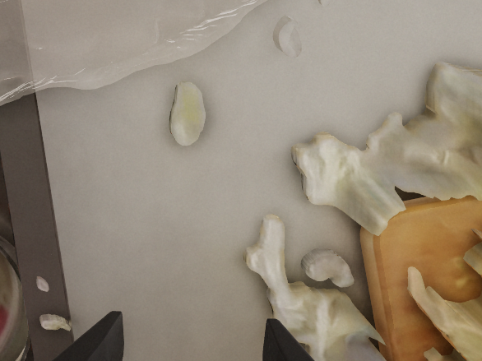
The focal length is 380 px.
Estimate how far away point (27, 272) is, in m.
0.194
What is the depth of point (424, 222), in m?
0.176
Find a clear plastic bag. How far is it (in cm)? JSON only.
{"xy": [40, 5], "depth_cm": 16.7}
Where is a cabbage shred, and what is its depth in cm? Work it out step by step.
Location: (185, 105)
Edge pixels: (181, 145), (194, 84)
Apparent size = √((194 − 181)² + (145 − 84)²) = 62 px
True size ≈ 3.0 cm
Depth = focal length × true size / apparent size = 380 × 3.0 / 62 = 18.4 cm
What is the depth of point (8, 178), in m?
0.192
